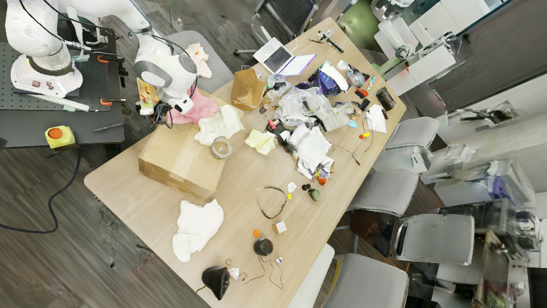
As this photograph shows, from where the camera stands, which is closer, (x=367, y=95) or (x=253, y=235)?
(x=253, y=235)

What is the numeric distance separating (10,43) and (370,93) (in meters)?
2.322

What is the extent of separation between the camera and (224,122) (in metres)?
1.165

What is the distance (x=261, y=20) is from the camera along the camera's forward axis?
2461 millimetres

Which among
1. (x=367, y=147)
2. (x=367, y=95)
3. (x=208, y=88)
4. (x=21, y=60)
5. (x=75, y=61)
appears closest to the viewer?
(x=21, y=60)

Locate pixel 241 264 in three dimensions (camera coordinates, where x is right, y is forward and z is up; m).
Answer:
(-0.170, 1.323, -0.596)

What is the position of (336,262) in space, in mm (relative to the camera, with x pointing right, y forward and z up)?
(475, 1854, -814)

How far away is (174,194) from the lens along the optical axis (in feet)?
4.205

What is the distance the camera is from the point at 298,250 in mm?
1493

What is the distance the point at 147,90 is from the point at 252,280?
1064 millimetres

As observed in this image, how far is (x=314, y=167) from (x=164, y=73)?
1.208 m

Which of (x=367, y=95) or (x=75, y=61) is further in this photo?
(x=367, y=95)

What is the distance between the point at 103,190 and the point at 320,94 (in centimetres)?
147.9

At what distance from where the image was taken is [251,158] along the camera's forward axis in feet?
5.068

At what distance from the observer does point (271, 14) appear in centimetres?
235.8

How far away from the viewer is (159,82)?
0.781 metres

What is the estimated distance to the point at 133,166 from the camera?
1238 mm
